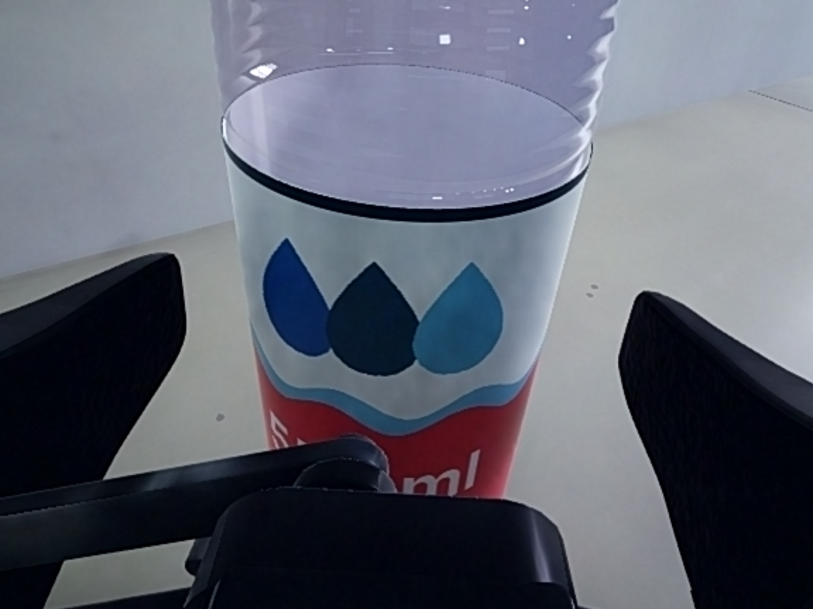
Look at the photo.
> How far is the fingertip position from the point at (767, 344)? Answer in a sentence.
The distance from the fingertips to the point at (767, 344) is 21.0 cm.
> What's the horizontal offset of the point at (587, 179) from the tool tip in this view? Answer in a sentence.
Lining my fingers up with the point at (587, 179) takes a sideways move of 11.1 cm right.
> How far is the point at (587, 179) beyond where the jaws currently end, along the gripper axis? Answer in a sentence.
Along the gripper's pointing direction, the point at (587, 179) lies ahead of the fingertips by 26.4 cm.
